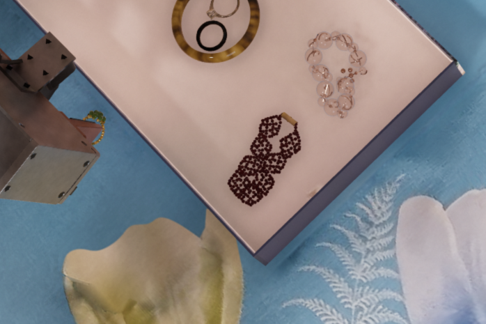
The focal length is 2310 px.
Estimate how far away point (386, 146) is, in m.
1.556
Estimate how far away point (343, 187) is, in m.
1.556
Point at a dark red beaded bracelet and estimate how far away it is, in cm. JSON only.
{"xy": [239, 195], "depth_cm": 157.8}
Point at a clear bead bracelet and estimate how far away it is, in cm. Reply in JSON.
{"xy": [335, 104], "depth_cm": 156.5}
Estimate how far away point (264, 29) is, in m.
1.610
